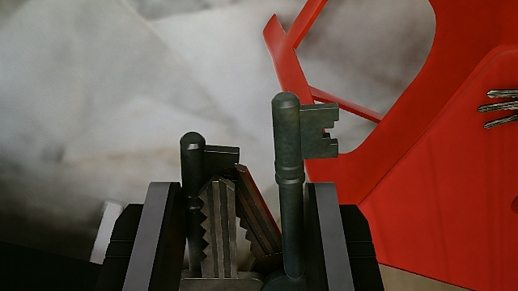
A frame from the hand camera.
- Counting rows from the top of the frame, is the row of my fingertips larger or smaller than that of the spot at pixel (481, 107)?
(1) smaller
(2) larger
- (2) larger
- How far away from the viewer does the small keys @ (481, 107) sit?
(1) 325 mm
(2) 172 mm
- (1) 325 mm
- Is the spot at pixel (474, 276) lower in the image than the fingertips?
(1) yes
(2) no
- (1) yes
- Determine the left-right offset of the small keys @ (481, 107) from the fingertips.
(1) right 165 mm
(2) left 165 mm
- (1) right 165 mm
